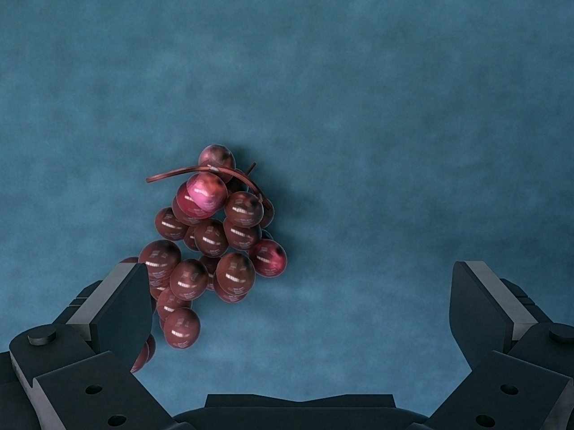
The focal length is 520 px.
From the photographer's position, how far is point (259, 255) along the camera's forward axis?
0.267 m

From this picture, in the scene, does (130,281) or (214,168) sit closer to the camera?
(130,281)

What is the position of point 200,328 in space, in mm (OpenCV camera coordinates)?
(-44, 57, 260)

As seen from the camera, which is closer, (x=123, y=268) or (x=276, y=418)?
(x=276, y=418)

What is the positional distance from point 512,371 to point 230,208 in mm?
187

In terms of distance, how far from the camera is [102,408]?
7.3cm

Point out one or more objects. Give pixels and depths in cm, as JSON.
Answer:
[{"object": "dark red grapes", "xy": [180, 221], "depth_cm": 27.7}]

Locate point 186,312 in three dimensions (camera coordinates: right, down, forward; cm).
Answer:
(-5.0, 4.9, 25.7)

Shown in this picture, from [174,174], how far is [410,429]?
0.713 feet

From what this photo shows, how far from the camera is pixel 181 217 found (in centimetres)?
26.6

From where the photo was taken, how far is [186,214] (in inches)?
10.39

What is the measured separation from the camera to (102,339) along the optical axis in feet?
0.366

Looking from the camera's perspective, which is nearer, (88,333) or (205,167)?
(88,333)

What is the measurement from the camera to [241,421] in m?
0.079

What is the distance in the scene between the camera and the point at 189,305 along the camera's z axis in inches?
10.68

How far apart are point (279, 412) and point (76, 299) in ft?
0.233

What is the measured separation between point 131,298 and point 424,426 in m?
0.086

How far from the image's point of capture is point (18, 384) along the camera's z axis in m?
0.097
